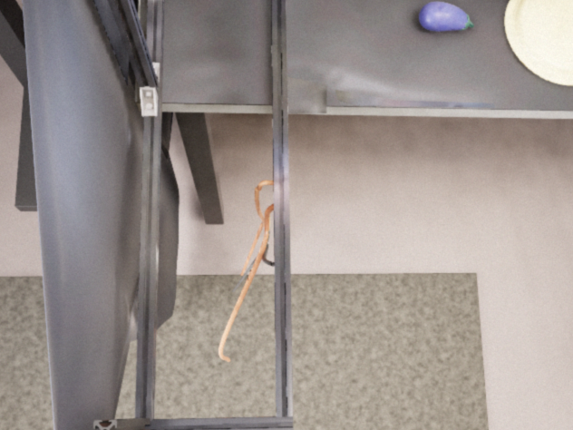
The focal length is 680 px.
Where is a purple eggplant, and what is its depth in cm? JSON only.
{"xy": [442, 11], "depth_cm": 92.2}
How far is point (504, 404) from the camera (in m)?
1.599
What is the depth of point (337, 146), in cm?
169.8
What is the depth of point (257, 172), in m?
1.661
